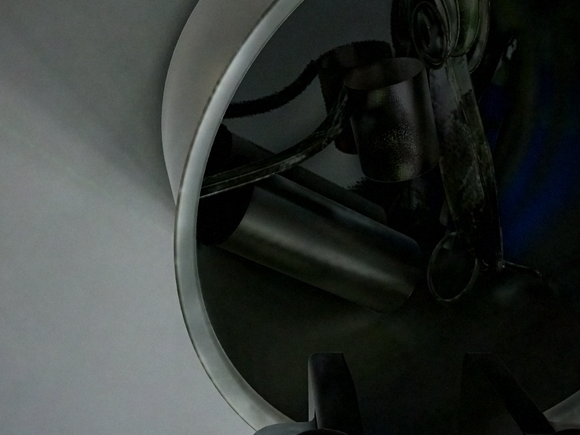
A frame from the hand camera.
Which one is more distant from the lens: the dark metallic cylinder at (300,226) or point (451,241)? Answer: Point (451,241).
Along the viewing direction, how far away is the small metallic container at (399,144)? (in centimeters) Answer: ~28.3 centimeters.
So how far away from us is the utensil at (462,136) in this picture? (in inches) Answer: ~11.4 inches.
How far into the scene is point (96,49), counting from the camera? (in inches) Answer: ~10.8 inches.
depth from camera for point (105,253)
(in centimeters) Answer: ~30.5 centimeters.
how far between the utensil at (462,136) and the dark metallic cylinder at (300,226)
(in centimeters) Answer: ~6.8 centimeters.
